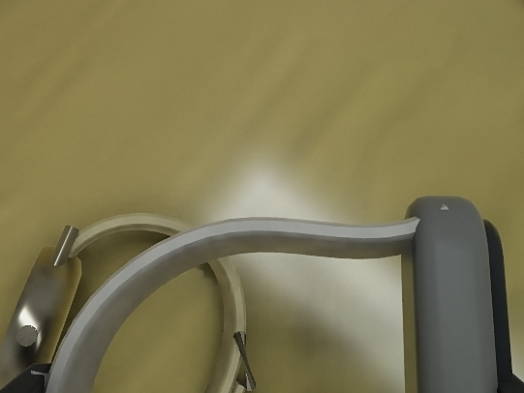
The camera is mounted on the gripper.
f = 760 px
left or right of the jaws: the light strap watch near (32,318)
Left, judging by the image.

